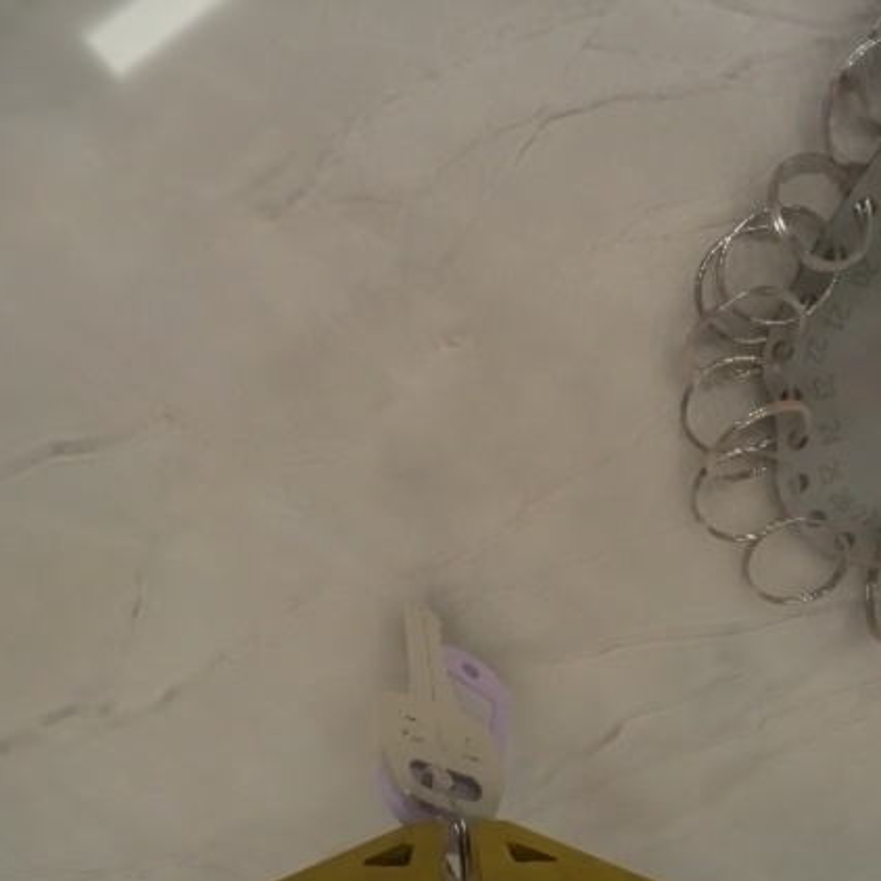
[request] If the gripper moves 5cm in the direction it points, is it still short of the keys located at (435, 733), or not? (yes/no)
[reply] no
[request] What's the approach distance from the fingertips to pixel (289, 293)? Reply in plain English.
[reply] 7.7cm from the fingertips.
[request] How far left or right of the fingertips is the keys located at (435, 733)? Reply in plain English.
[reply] Roughly 0.4cm to the left for the keys located at (435, 733).
